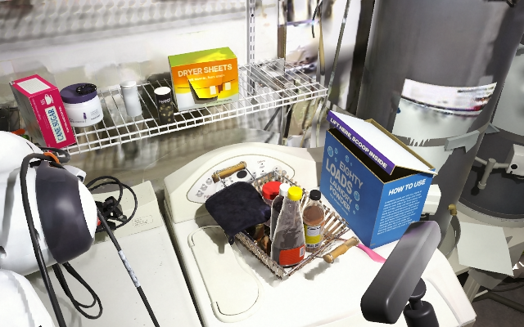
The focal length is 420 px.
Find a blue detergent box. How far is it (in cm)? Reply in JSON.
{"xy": [364, 176], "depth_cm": 110.0}
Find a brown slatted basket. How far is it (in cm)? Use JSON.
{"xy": [327, 258], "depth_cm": 95.4}
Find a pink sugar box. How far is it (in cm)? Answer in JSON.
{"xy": [43, 121], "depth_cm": 95.2}
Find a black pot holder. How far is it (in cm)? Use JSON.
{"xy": [236, 211], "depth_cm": 113.3}
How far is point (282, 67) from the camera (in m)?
1.582
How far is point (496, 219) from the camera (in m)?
1.917
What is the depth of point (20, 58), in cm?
116.3
